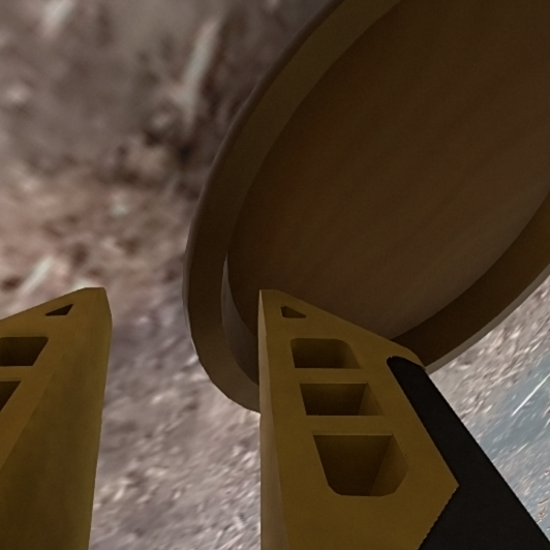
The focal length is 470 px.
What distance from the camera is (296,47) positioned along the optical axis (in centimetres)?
7.7

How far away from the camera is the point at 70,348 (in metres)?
0.083

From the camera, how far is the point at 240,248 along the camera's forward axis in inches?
4.70

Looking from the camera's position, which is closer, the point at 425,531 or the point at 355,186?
the point at 425,531

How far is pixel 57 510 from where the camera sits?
0.260 feet

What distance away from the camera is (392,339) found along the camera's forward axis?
0.192m

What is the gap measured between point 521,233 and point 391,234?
0.068 m

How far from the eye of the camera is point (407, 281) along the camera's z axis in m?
0.175

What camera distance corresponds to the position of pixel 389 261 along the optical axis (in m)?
0.162

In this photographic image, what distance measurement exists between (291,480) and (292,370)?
0.83 inches

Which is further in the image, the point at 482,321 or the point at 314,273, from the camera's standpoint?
the point at 482,321

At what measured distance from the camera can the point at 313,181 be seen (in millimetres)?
118

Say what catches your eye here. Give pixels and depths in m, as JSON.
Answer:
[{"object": "wooden dish", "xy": [358, 150], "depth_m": 0.120}]

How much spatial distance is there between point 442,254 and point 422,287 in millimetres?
15

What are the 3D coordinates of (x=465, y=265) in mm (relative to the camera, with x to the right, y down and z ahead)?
(71, -7, 186)

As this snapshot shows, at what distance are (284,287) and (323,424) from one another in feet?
0.241

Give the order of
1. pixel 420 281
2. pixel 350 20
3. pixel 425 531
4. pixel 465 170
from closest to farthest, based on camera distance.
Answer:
pixel 425 531 → pixel 350 20 → pixel 465 170 → pixel 420 281

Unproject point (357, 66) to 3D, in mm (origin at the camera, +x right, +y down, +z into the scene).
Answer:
(19, -48, 100)
